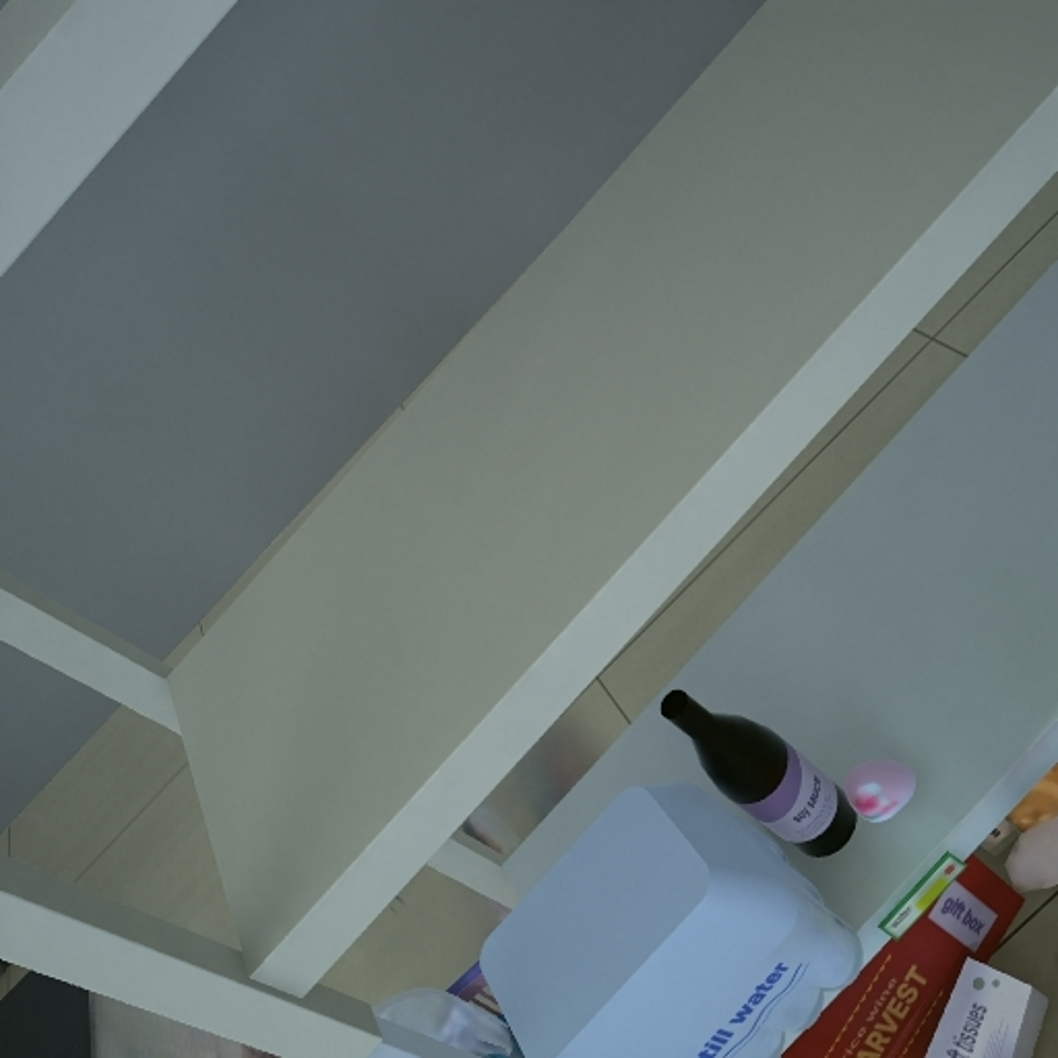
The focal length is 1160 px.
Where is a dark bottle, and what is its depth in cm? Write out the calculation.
Pixel: (798, 796)
Edge pixels: (731, 799), (782, 737)
Apparent size = sqrt((782 - 731)^2 + (799 - 737)^2) = 80 px
Real size ≈ 7.3 cm
Distance = focal length * real size / apparent size = 1160 * 7.3 / 80 = 105.8 cm
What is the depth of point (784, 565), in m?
1.368
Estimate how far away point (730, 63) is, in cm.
104.7
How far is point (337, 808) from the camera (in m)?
0.829
